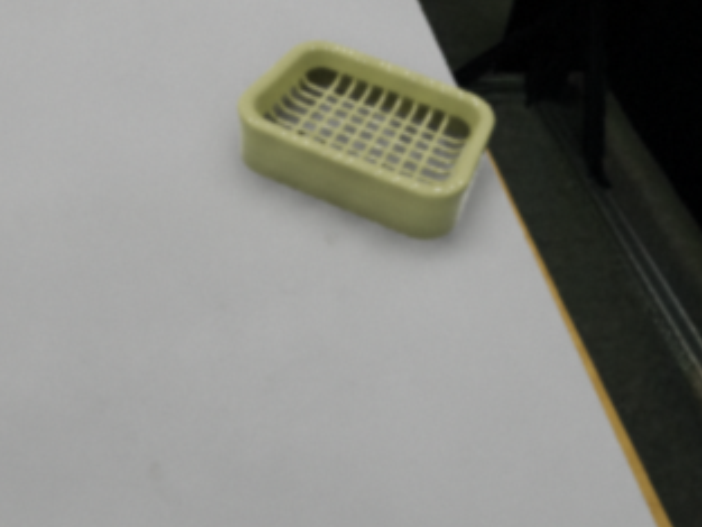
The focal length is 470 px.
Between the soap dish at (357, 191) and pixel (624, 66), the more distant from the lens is pixel (624, 66).
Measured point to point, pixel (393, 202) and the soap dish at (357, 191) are 0.019 m apart.
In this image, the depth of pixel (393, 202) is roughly 0.223 m.
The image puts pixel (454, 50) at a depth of 1.448 m.
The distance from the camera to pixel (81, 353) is 0.200 m.
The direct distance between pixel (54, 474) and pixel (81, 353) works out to 0.041 m.
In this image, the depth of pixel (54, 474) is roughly 0.178 m.
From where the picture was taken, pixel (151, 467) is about 0.180 m away.
